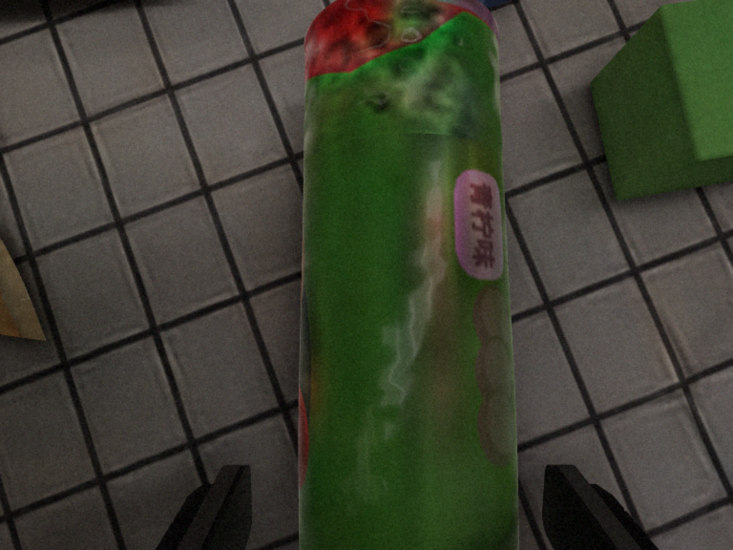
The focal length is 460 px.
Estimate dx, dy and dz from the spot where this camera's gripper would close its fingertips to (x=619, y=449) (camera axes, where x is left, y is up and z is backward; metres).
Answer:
(-0.090, -0.005, -0.039)

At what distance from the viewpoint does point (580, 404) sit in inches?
7.07

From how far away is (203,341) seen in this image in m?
0.184

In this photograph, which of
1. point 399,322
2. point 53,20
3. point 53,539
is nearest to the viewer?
point 399,322

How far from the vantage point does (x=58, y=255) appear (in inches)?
7.40

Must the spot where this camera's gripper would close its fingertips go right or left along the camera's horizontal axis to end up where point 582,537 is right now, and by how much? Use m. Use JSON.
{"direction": "right", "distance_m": 0.043}

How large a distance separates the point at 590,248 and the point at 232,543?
16.4 cm

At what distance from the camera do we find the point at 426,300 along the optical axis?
4.59 inches

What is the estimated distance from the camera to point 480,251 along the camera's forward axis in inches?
4.87

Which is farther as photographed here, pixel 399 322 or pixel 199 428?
pixel 199 428

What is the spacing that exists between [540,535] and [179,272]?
17.6 cm

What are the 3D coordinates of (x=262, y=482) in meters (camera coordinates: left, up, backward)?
(0.040, -0.081, -0.178)

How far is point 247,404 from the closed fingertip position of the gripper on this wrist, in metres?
0.071

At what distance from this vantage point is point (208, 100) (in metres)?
0.194

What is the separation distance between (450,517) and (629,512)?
0.107m

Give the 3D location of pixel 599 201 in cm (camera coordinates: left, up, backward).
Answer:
(-9.6, 3.0, -18.8)

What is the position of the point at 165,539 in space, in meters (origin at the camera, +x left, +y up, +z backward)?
(0.046, -0.061, -0.105)

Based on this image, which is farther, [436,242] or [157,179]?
[157,179]

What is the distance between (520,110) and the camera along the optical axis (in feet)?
0.630

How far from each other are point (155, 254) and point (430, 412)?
134 mm

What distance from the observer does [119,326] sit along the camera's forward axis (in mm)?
185

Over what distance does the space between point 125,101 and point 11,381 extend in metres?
0.124

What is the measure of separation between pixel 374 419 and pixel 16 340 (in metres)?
0.160

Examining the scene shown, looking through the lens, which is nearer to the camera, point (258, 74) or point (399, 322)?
point (399, 322)

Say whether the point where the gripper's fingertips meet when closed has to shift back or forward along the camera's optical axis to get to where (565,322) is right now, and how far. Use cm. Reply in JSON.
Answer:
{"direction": "forward", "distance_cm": 4.4}

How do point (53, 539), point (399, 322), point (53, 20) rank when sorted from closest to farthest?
point (399, 322)
point (53, 539)
point (53, 20)

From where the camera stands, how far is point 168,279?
0.186m
